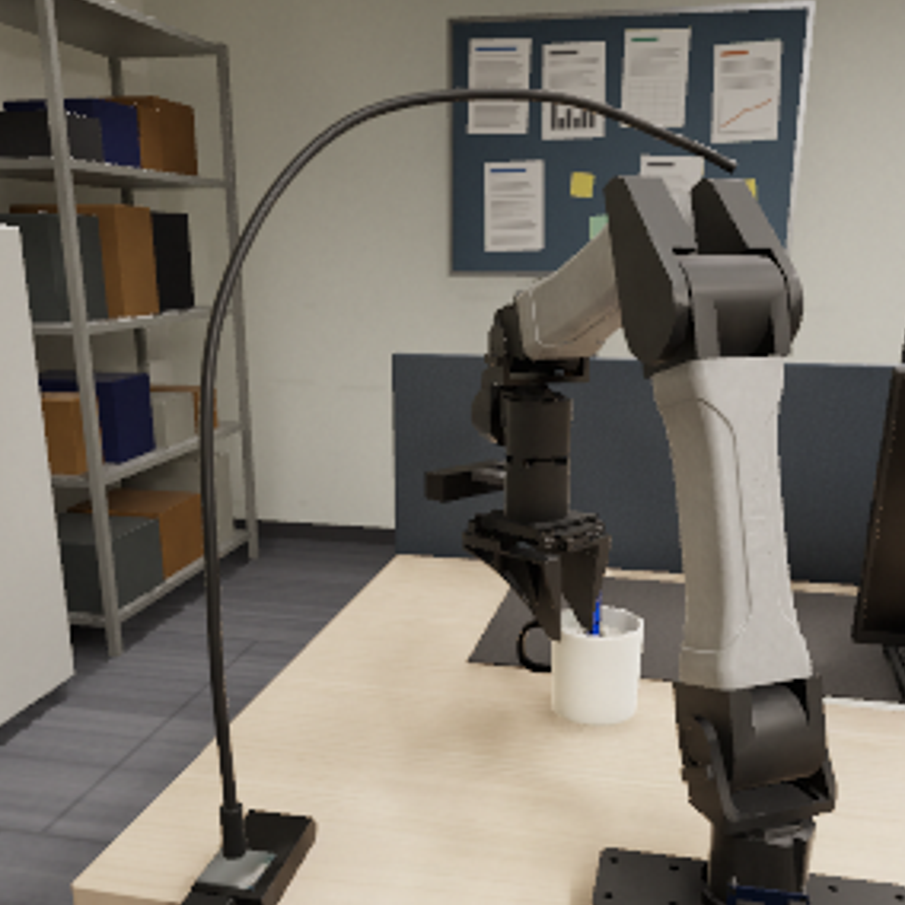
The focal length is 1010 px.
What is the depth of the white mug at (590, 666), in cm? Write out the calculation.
True size ≈ 11.6 cm
Edge pixels: (520, 666), (640, 666)
Apparent size = 640 - 520 = 120 px
Depth = focal length * true size / apparent size = 1010 * 11.6 / 120 = 97.6 cm
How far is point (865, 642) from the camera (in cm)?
105.5
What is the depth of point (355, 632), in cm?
113.7
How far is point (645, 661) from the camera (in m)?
1.047
